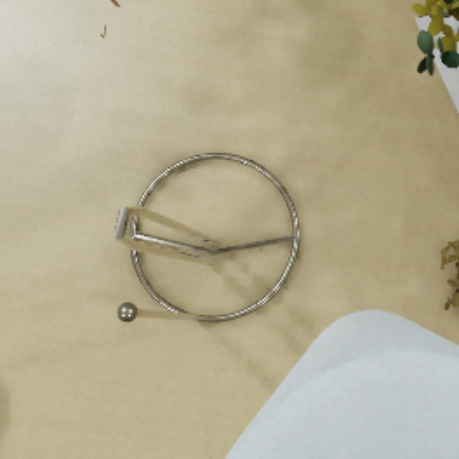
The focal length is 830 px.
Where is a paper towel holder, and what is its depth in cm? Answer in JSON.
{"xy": [124, 214], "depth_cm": 38.4}
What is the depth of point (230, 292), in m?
0.65
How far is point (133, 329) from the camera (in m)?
0.64
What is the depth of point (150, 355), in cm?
63.9
